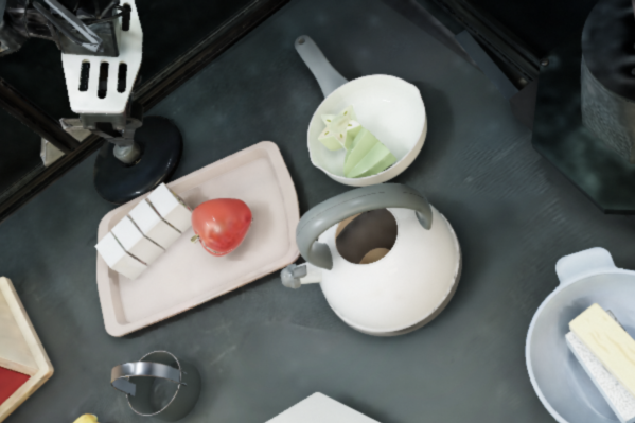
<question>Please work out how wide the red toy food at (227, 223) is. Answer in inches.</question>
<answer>~2.1 in.</answer>
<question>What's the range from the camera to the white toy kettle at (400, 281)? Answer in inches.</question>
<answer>~19.7 in.</answer>
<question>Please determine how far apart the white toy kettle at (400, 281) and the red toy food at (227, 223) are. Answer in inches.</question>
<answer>~7.4 in.</answer>
